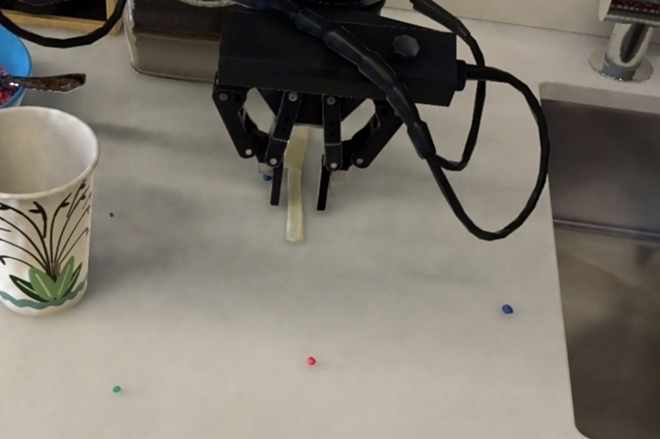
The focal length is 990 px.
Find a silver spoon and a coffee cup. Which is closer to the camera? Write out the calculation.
Silver spoon: at (51, 82), depth ≈ 69.4 cm
Coffee cup: at (57, 206), depth ≈ 57.3 cm
Compare the depths: 57.3 < 69.4
Closer to the camera: coffee cup
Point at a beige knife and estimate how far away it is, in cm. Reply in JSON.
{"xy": [293, 216], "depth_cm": 72.6}
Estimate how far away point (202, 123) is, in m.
0.805
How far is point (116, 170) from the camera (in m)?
0.755
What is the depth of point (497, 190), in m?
0.771
